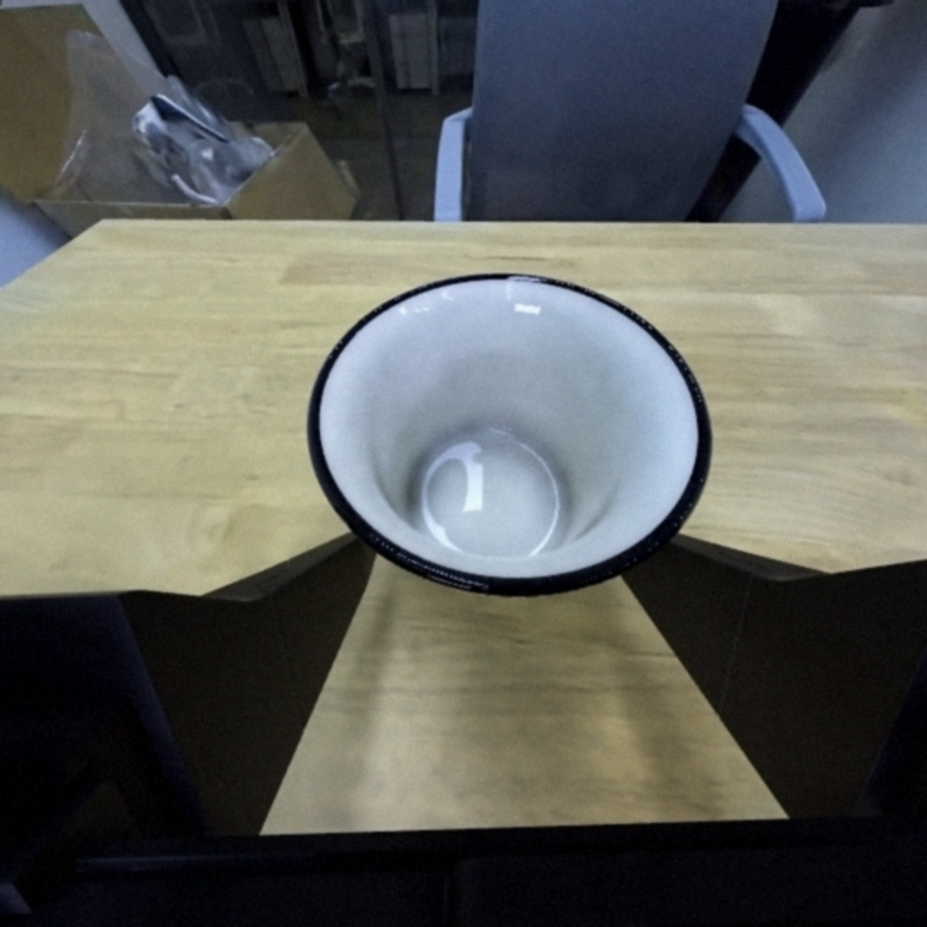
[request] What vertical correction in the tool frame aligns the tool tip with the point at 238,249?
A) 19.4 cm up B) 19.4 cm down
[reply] A
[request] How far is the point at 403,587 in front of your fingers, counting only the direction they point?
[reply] 1.1 cm.
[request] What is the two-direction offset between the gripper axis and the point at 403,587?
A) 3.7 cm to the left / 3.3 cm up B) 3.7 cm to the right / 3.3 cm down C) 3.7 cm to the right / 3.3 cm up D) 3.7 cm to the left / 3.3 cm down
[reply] D
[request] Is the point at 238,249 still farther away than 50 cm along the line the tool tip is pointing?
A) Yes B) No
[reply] B
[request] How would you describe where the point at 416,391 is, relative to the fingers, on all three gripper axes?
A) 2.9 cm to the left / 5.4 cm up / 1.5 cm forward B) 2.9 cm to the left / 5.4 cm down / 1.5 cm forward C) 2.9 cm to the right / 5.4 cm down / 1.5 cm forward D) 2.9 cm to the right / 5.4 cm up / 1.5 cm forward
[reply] A
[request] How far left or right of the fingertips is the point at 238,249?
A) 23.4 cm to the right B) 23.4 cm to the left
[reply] B
